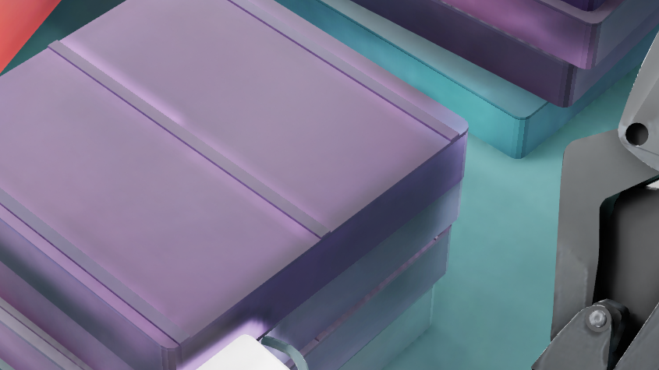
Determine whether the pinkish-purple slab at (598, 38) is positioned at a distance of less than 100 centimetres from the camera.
Yes

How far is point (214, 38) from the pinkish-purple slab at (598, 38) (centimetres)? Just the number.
14.6

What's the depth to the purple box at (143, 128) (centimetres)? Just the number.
55.7

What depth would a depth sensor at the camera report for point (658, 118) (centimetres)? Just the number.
34.5

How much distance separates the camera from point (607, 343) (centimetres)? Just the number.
36.5

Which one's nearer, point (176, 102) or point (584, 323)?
point (584, 323)

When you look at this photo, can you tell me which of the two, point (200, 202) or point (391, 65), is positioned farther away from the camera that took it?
point (391, 65)

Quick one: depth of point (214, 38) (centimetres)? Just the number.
58.8

